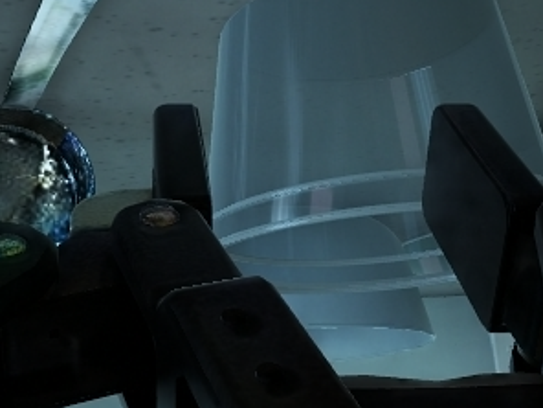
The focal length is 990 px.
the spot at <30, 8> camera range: 28 cm
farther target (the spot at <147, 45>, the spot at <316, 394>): the spot at <147, 45>
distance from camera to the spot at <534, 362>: 14 cm
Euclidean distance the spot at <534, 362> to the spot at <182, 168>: 5 cm
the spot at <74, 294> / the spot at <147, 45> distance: 21 cm
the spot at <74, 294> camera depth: 11 cm
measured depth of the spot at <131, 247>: 12 cm
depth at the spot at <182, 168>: 14 cm
